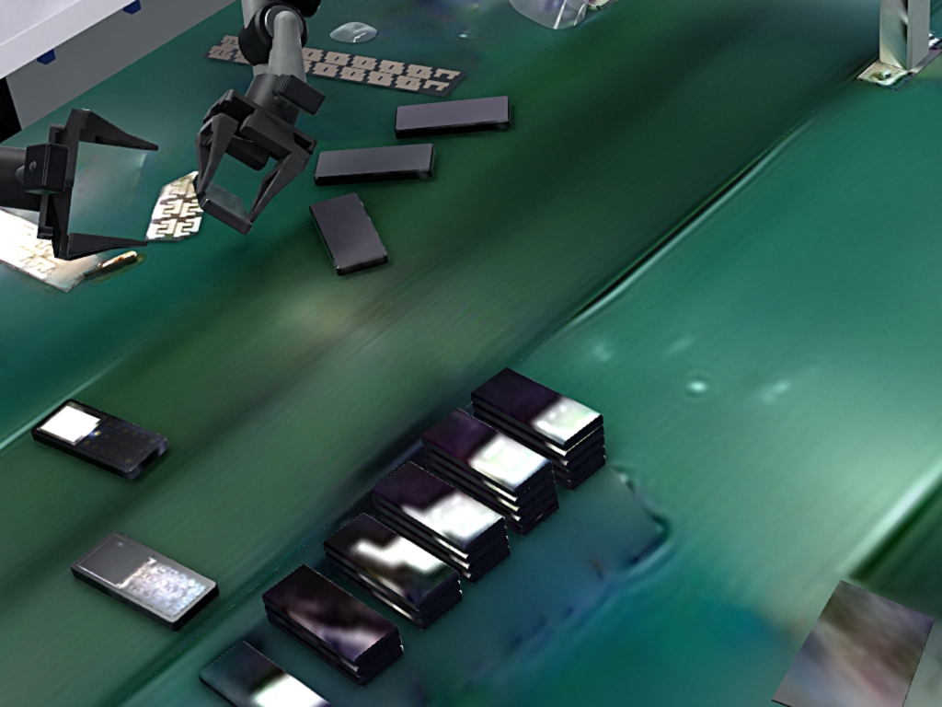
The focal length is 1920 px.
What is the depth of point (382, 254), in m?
1.882
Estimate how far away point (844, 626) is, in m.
1.438
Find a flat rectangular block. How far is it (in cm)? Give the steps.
Position in the image: (423, 160)
Edges: (315, 169), (434, 160)
Size in pixels = √((434 - 315)² + (169 - 160)²) = 119 px
Real size ≈ 12.6 cm
Distance from the camera = focal length × real size / size in pixels = 1920 × 12.6 / 119 = 203.3 cm
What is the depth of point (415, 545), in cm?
152.1
